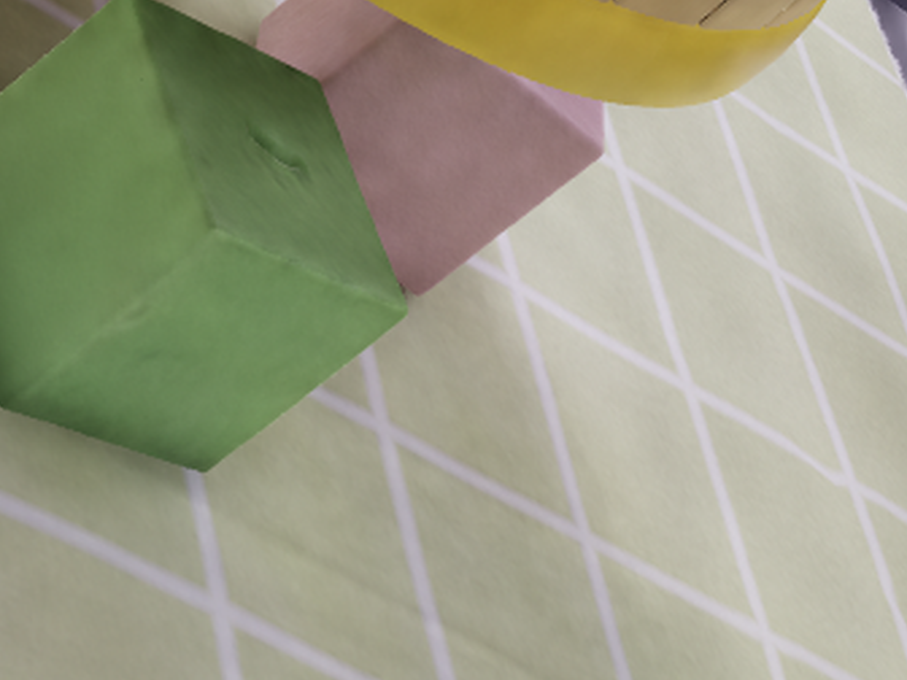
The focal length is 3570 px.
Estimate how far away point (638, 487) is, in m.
0.495
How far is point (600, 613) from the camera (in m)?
0.463
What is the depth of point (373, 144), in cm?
46.7
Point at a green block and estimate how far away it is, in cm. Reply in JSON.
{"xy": [147, 203], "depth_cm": 38.2}
